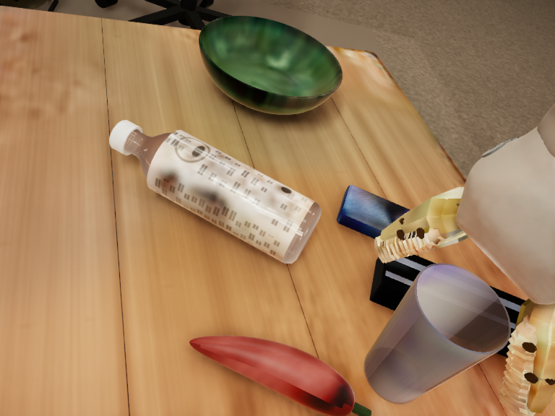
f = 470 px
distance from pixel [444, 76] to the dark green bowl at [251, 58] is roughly 59 inches
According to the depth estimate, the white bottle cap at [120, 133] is 18 inches from the camera.
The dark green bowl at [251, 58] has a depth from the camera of 27 inches.
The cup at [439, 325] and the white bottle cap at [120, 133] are 13 inches apart.
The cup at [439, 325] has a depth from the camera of 15 inches.
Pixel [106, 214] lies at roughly 17 inches from the camera.
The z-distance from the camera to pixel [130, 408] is 13 inches.
